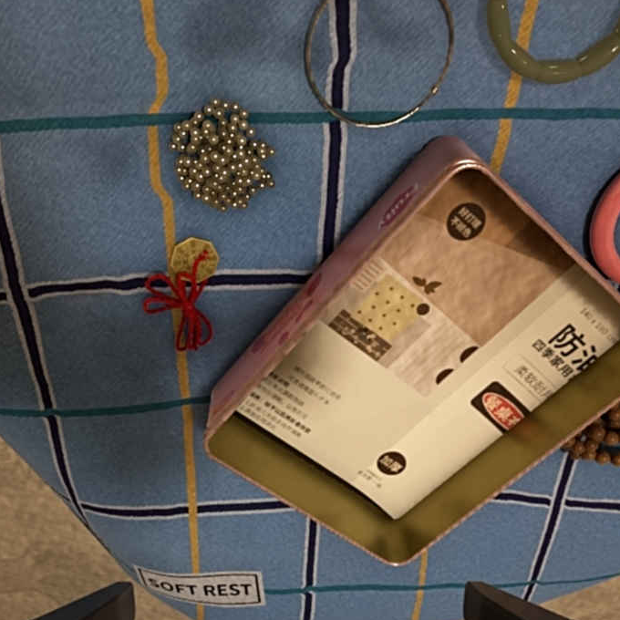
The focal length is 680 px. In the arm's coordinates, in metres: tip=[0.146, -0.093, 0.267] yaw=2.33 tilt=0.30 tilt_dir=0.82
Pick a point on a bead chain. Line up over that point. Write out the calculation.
Bead chain: pixel (241, 152)
Going straight down, the gripper lands at: (287, 254)
Error right in the picture: about -0.021 m
Error up in the picture: about 0.057 m
Picture right, in the arm's axes = (cos(yaw), sin(yaw)) = (cos(2.33), sin(2.33)) = (-0.688, 0.725)
Picture up, in the arm's axes = (-sin(yaw), cos(yaw)) = (-0.725, -0.688)
Move = error right * picture right + error up * picture up = -0.021 * (-0.688, 0.725) + 0.057 * (-0.725, -0.688) = (-0.027, -0.054) m
Target = tip + move = (0.146, -0.093) + (-0.027, -0.054) = (0.119, -0.147) m
Distance to move = sqrt((-0.027)^2 + (-0.054)^2) = 0.060 m
Lined up before the move (within 0.02 m)? 0.060 >= 0.02, so no
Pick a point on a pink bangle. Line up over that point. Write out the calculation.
Pink bangle: pixel (603, 228)
Going straight down, the gripper lands at: (287, 254)
Error right in the picture: about 0.158 m
Error up in the picture: about 0.017 m
Picture right, in the arm's axes = (cos(yaw), sin(yaw)) = (cos(2.33), sin(2.33)) = (-0.688, 0.725)
Picture up, in the arm's axes = (-sin(yaw), cos(yaw)) = (-0.725, -0.688)
Move = error right * picture right + error up * picture up = 0.158 * (-0.688, 0.725) + 0.017 * (-0.725, -0.688) = (-0.121, 0.103) m
Target = tip + move = (0.146, -0.093) + (-0.121, 0.103) = (0.025, 0.010) m
Distance to move = sqrt((-0.121)^2 + 0.103^2) = 0.159 m
Lined up before the move (within 0.02 m)? 0.159 >= 0.02, so no
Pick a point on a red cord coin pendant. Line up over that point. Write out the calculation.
Red cord coin pendant: pixel (194, 263)
Going straight down, the gripper lands at: (287, 254)
Error right in the picture: about -0.047 m
Error up in the picture: about -0.001 m
Picture right, in the arm's axes = (cos(yaw), sin(yaw)) = (cos(2.33), sin(2.33)) = (-0.688, 0.725)
Picture up, in the arm's axes = (-sin(yaw), cos(yaw)) = (-0.725, -0.688)
Move = error right * picture right + error up * picture up = -0.047 * (-0.688, 0.725) + (-0.001) * (-0.725, -0.688) = (0.033, -0.033) m
Target = tip + move = (0.146, -0.093) + (0.033, -0.033) = (0.179, -0.126) m
Distance to move = sqrt(0.033^2 + (-0.033)^2) = 0.047 m
Lined up before the move (within 0.02 m)? 0.047 >= 0.02, so no
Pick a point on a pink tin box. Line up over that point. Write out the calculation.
Pink tin box: pixel (601, 391)
Going straight down, the gripper lands at: (287, 254)
Error right in the picture: about 0.168 m
Error up in the picture: about -0.063 m
Picture right, in the arm's axes = (cos(yaw), sin(yaw)) = (cos(2.33), sin(2.33)) = (-0.688, 0.725)
Picture up, in the arm's axes = (-sin(yaw), cos(yaw)) = (-0.725, -0.688)
Move = error right * picture right + error up * picture up = 0.168 * (-0.688, 0.725) + (-0.063) * (-0.725, -0.688) = (-0.070, 0.165) m
Target = tip + move = (0.146, -0.093) + (-0.070, 0.165) = (0.076, 0.072) m
Distance to move = sqrt((-0.070)^2 + 0.165^2) = 0.179 m
Lined up before the move (within 0.02 m)? 0.179 >= 0.02, so no
